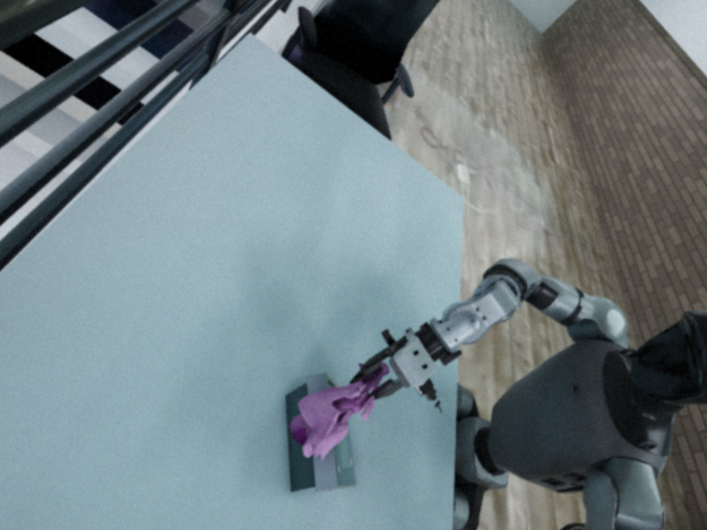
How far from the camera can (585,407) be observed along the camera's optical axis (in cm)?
61.8

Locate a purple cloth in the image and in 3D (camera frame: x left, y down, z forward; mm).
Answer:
(332,409), at (26, 175, 496)

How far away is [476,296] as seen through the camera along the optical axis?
56.6cm

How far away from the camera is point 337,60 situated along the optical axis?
186.8 centimetres

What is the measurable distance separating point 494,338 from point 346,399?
2.054 metres

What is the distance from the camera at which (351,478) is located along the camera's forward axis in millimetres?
613

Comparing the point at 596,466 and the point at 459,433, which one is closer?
the point at 596,466

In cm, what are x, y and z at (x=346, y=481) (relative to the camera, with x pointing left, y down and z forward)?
(0.9, 30.7, 58.1)

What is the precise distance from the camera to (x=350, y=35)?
5.797 feet

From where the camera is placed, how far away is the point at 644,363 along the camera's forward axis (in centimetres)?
56.2

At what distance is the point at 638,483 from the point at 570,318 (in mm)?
250

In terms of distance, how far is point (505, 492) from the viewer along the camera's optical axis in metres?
1.861

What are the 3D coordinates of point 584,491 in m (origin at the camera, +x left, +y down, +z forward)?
(-0.329, 0.323, 0.585)

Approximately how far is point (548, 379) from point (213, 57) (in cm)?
145.9

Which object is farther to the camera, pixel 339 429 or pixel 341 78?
pixel 341 78

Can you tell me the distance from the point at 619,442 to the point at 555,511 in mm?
1809

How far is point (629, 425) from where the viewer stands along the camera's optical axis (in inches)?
22.82

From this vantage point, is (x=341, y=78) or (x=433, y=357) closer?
(x=433, y=357)
